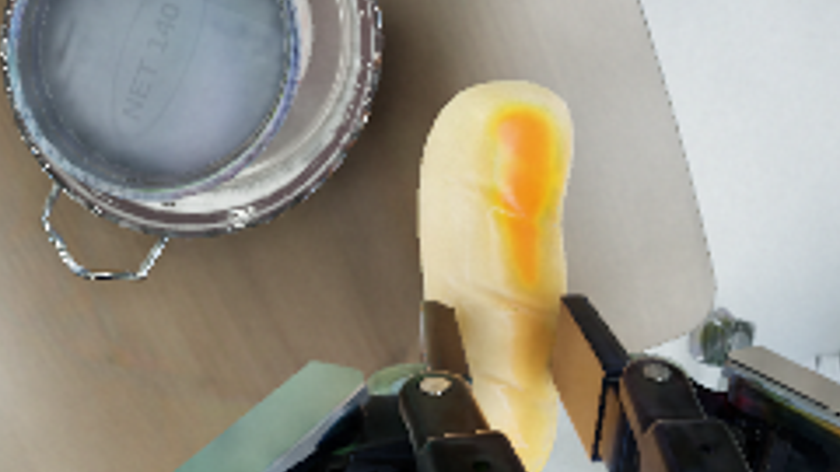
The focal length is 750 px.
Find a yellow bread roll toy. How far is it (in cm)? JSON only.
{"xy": [477, 211], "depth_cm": 15.0}
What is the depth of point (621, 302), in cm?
23.7
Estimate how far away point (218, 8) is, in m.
0.150
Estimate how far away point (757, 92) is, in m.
0.890
